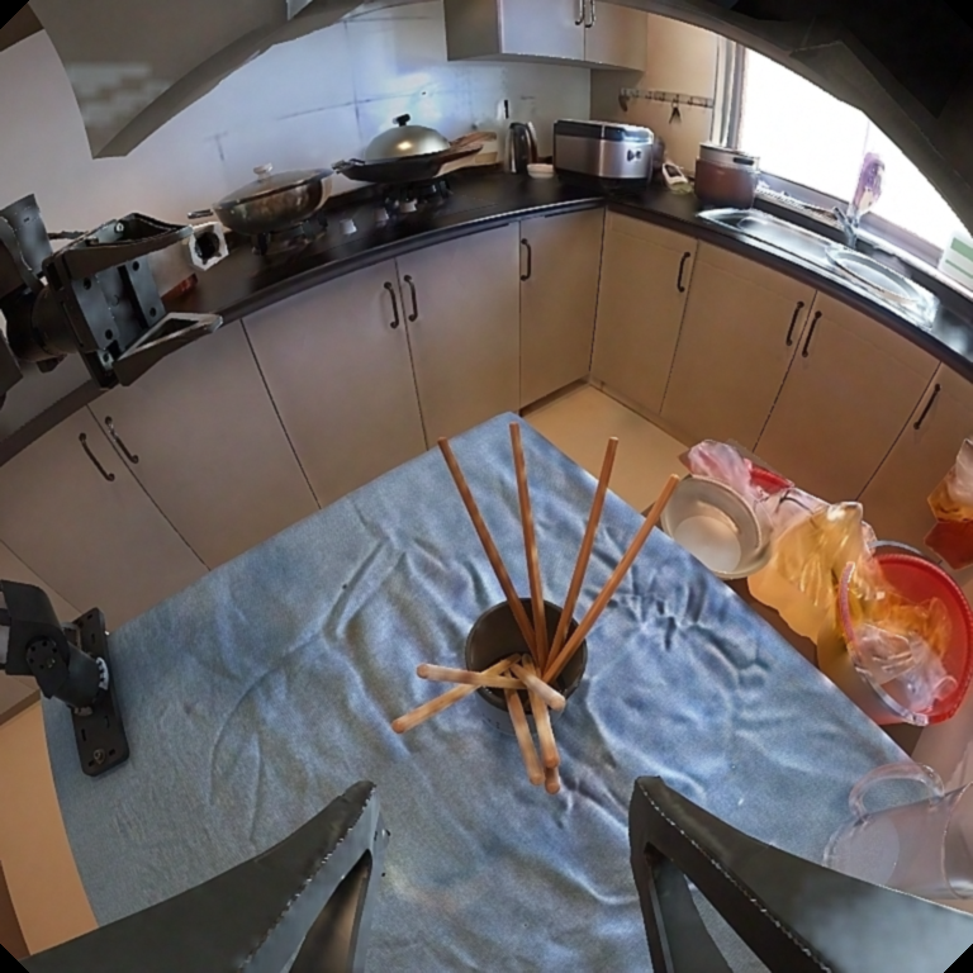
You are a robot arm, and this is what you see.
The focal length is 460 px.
Prompt: Determine which is closer to the fingertips between the wooden chopstick at [603, 594] and the point at [60, 266].
(A) the wooden chopstick at [603, 594]
(B) the point at [60, 266]
Response: A

Prompt: In the tool frame, what's the up-or-down component of the offset to the point at [63, 321] from the tool axis?
(A) 0.150m up
(B) 0.150m down
Response: A

Prompt: What is the forward (approach-axis) distance from the jaw tips to the point at [499, 622]?
(A) 0.135m
(B) 0.441m
(C) 0.074m
(D) 0.244m
Response: D

Prompt: Tell me the sideways offset of the point at [63, 321] relative to the end effector.
(A) 0.264m to the left
(B) 0.264m to the right
Response: A

Prompt: What's the remaining forward stroke to the point at [63, 321]?
(A) 0.130m
(B) 0.183m
Response: A

